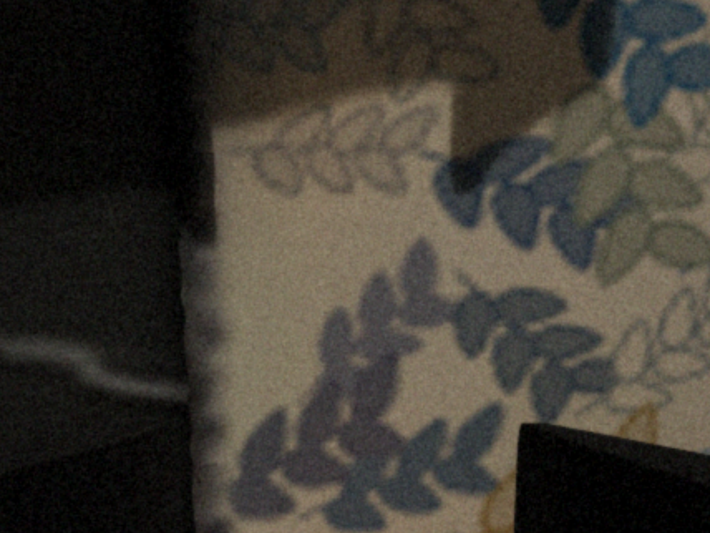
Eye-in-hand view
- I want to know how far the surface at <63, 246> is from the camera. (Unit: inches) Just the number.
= 4.7
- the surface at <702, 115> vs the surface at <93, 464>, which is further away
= surface at <702, 115>
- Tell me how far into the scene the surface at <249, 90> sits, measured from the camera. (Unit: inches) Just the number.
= 4.6
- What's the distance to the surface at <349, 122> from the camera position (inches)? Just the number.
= 4.8
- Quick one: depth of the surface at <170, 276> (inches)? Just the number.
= 5.1
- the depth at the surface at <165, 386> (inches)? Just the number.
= 5.2
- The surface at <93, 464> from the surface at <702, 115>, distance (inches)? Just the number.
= 4.1
